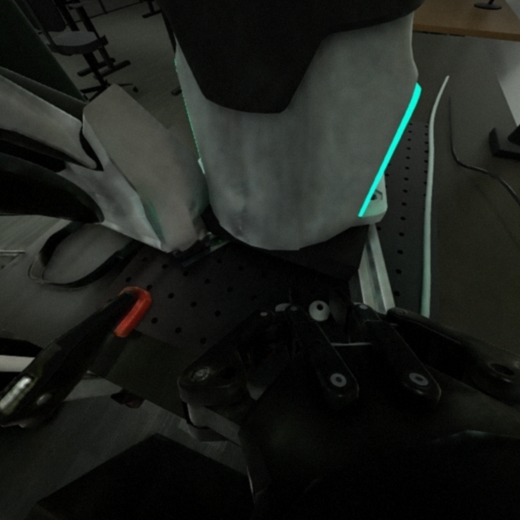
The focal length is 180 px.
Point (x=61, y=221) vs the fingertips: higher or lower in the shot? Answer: higher
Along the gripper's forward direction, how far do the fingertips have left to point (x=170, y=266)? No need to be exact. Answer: 4cm
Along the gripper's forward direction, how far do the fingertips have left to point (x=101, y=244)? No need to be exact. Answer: 8cm
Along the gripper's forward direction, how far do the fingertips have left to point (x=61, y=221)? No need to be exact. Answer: 11cm
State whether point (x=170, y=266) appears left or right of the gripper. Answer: left
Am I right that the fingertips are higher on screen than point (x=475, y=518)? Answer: yes
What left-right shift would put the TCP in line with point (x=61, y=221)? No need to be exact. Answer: left 31cm
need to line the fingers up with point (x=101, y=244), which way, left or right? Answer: left
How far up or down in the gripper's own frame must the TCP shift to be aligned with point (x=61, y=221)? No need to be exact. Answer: up 6cm
